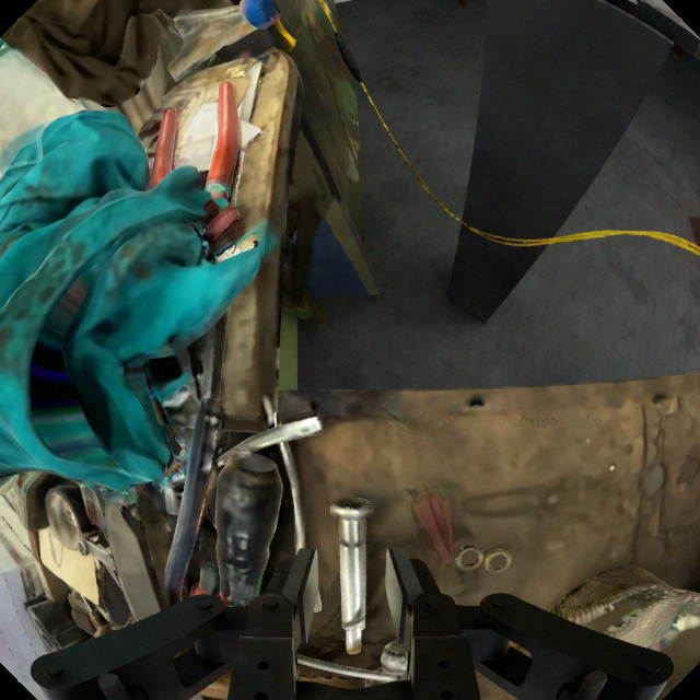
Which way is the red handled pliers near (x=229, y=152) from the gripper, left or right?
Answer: left
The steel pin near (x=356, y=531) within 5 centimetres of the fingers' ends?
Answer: yes
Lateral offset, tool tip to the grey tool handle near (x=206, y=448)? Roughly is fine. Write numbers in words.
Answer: six centimetres to the left
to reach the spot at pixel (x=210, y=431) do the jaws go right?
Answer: no
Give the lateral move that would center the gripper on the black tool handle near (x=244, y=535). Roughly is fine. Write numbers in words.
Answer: four centimetres to the left
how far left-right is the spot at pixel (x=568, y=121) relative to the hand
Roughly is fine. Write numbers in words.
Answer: nineteen centimetres to the right
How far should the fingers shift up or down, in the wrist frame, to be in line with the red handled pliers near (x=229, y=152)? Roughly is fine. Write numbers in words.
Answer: twenty centimetres up
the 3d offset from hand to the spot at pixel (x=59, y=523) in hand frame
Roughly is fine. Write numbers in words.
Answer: twenty-two centimetres to the left; four centimetres down; five centimetres forward
